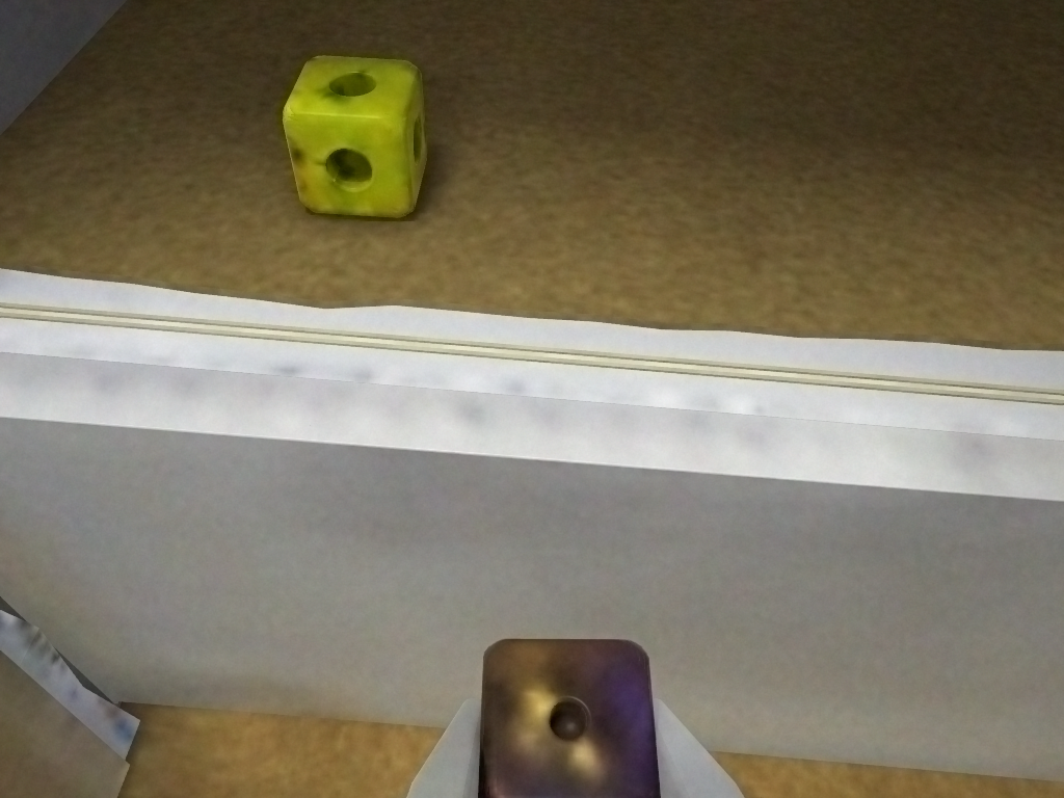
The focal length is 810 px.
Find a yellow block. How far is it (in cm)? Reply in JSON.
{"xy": [383, 156], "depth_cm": 24.5}
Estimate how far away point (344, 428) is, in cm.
21.0
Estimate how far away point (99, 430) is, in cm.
21.0
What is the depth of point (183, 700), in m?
0.40
